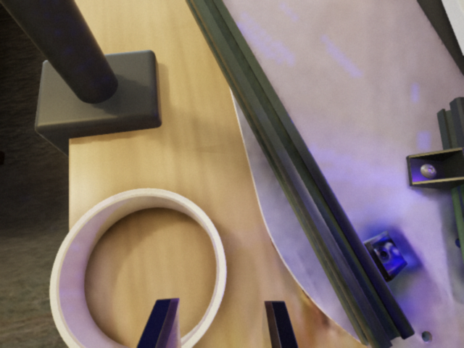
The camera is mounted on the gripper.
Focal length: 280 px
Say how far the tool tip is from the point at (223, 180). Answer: The point at (223, 180) is 9.8 cm away.
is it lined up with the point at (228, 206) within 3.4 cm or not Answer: yes
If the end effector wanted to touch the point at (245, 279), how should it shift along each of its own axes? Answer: Move the gripper 1.1 cm to the right, 1.9 cm down and 6.3 cm forward.
